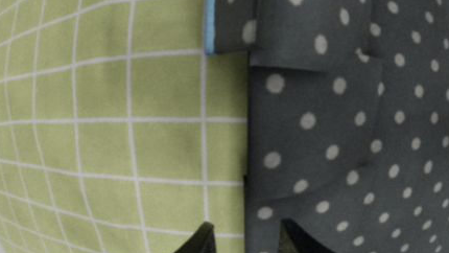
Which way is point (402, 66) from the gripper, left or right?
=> right
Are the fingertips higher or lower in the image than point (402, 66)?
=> In the image, the fingertips appear lower than point (402, 66).
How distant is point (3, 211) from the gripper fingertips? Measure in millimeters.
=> approx 297 mm
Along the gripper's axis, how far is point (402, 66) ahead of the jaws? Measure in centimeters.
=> It's 1.9 cm.
